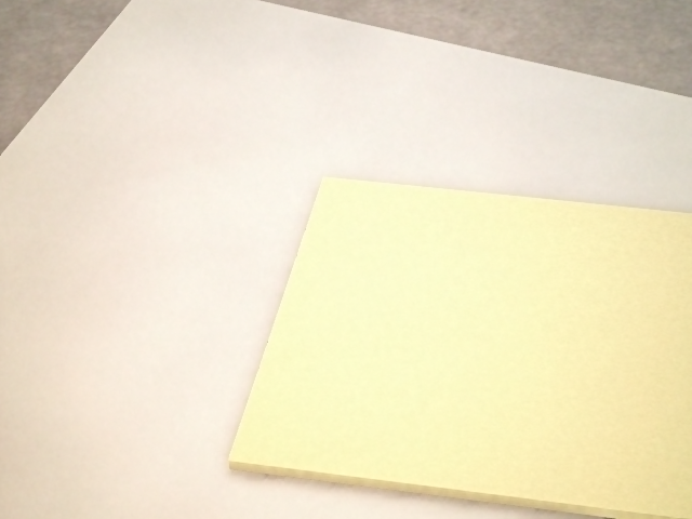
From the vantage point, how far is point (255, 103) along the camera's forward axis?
48.77 inches

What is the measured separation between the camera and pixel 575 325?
1.08 m

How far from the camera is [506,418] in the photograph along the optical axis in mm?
1038

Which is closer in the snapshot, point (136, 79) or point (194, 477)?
point (194, 477)

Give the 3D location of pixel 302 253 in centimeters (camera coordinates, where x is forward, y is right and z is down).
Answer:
(113.2, -2.3, -0.3)

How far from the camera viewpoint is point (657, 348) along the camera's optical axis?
1.07 meters

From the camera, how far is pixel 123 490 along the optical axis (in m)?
1.03

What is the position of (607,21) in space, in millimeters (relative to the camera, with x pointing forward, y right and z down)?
(2460, 301, -274)

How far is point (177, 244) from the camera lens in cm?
115.4

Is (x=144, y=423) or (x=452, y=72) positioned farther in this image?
(x=452, y=72)

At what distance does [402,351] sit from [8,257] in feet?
0.76

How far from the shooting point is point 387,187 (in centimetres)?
116.6

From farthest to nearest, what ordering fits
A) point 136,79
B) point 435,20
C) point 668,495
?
1. point 435,20
2. point 136,79
3. point 668,495

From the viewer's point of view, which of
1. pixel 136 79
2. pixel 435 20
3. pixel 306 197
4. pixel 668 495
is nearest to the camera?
pixel 668 495

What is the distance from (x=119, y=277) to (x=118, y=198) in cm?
6.4

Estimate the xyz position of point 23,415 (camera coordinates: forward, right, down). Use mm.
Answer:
(1068, -161, 78)

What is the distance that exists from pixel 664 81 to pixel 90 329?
4.507 feet

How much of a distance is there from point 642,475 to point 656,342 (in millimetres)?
88

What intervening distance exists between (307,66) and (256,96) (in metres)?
0.04

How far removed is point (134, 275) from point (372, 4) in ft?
4.63

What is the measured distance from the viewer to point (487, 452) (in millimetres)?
1023

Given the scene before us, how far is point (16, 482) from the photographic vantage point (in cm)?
103.6
